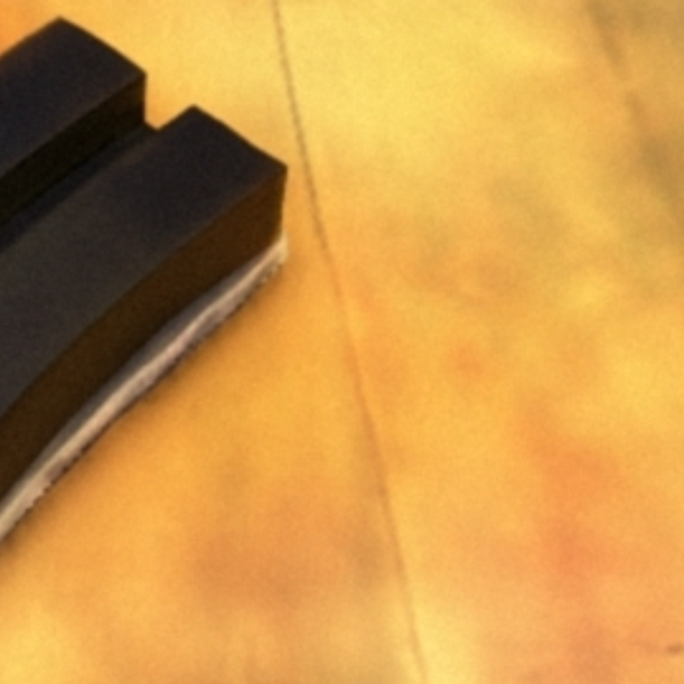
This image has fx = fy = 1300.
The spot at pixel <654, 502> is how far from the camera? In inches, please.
~10.1 inches

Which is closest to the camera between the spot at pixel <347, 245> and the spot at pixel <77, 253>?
the spot at pixel <77, 253>

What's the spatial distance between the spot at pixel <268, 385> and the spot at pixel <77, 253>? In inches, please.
~1.9 inches

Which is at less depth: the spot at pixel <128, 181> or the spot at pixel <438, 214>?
the spot at pixel <128, 181>

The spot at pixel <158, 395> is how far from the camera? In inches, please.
~10.1 inches

